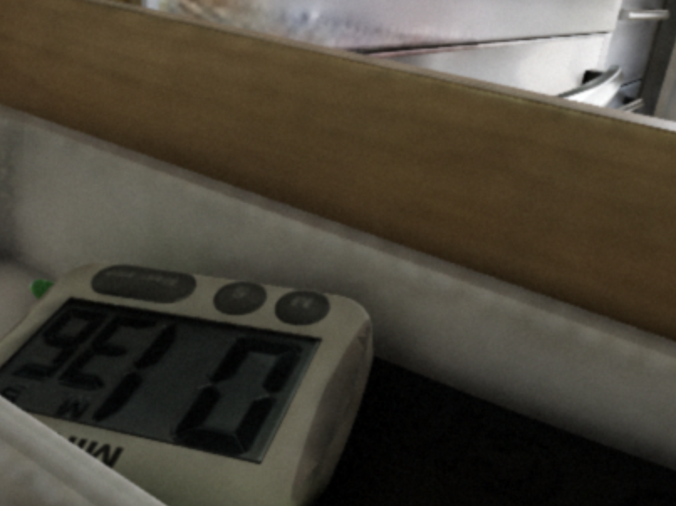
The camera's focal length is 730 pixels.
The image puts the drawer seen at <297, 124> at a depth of 181 mm.
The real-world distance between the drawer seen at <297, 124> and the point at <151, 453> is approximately 88 mm.
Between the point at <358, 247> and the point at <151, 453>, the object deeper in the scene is the point at <358, 247>.
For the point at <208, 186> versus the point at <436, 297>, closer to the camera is the point at <436, 297>.
